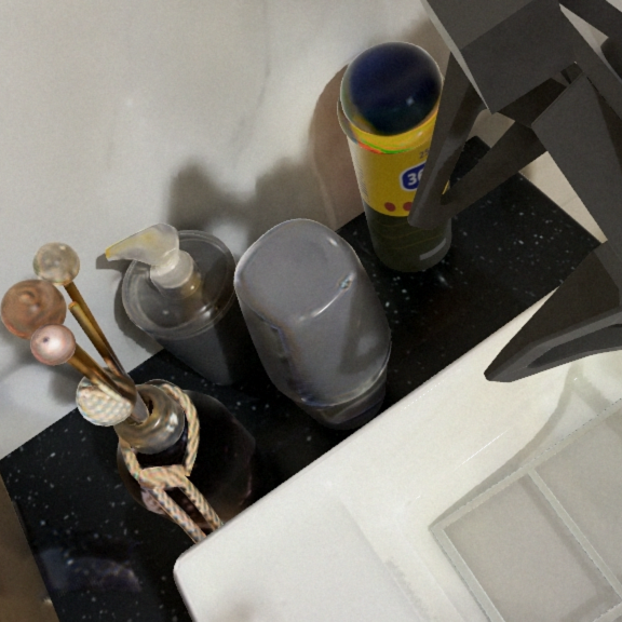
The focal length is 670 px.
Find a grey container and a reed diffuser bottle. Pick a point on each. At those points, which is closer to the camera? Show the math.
Grey container: pixel (319, 319), depth ≈ 34.1 cm
Reed diffuser bottle: pixel (220, 462), depth ≈ 39.9 cm
Compare the depths: 34.1 < 39.9
Answer: grey container
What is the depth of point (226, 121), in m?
0.425
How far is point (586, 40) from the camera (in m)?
0.205
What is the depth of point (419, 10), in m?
0.452
